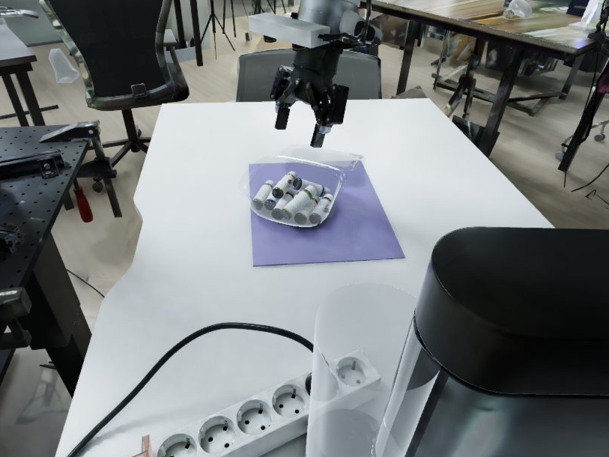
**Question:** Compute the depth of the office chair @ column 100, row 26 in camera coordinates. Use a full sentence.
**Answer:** The estimated depth of the office chair @ column 100, row 26 from the camera is 168.6 centimeters.

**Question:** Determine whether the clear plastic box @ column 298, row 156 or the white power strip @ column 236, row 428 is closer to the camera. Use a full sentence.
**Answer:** Of the clear plastic box @ column 298, row 156 and the white power strip @ column 236, row 428, the one in front from the camera's view is the white power strip.

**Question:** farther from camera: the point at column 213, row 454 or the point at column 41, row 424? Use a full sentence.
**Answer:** Between the point at column 213, row 454 and the point at column 41, row 424, the one lying at greater depth is the point at column 41, row 424.

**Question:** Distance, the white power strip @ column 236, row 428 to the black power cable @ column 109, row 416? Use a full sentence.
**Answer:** Between the white power strip @ column 236, row 428 and the black power cable @ column 109, row 416, the distance is 14.8 centimeters.

